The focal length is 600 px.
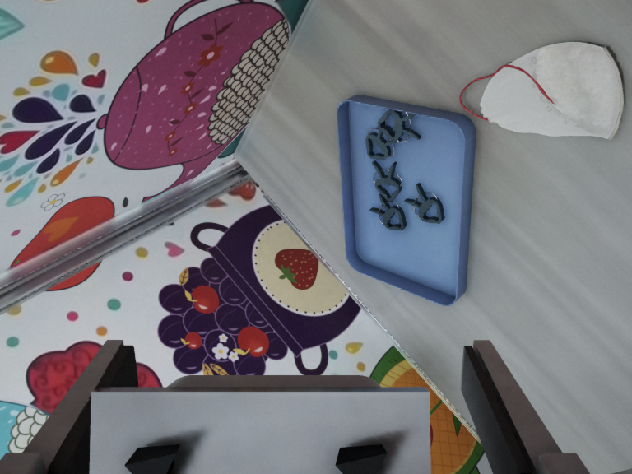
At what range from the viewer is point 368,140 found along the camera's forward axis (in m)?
0.795

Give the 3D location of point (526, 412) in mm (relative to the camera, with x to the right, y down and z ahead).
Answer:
(43, 36, 123)

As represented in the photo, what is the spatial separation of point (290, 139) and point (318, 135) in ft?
0.197

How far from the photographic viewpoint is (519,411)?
0.406 ft

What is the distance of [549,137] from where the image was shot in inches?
25.31

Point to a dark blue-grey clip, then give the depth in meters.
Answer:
(379, 170), 0.808 meters

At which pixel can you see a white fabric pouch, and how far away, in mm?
(572, 103), 598 mm

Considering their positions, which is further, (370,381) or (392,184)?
(392,184)

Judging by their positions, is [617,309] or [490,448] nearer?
[490,448]

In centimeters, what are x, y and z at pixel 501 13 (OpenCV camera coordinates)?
(19.0, -22.9, 61.5)

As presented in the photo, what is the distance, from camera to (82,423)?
121 millimetres

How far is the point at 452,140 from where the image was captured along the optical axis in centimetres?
72.0

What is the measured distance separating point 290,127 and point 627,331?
523mm

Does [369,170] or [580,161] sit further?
[369,170]

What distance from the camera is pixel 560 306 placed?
73.2 cm

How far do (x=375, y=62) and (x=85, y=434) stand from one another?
0.686 metres

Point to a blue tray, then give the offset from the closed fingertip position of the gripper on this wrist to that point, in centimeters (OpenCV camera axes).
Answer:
[417, 250], offset (14.6, -1.3, 68.8)

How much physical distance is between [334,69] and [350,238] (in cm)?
24.9

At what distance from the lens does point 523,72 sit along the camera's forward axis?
61.0 centimetres

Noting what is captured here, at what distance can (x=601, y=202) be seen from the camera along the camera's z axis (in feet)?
2.094
